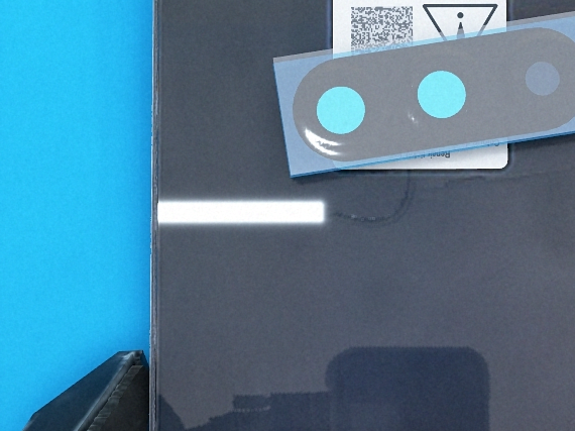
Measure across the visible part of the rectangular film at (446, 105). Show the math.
Real size ≈ 1.6 cm
Endpoints: (435, 32), (453, 149)
Size in pixels = sqrt((453 - 435)^2 + (149 - 32)^2) = 118 px
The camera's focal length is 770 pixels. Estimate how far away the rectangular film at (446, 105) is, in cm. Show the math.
Distance = focal length * real size / size in pixels = 770 * 1.6 / 118 = 10.4 cm
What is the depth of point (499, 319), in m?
0.107
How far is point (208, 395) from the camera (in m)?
0.107
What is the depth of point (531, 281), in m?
0.107
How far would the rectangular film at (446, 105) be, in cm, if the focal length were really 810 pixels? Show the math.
Distance = focal length * real size / size in pixels = 810 * 1.6 / 118 = 11.0 cm
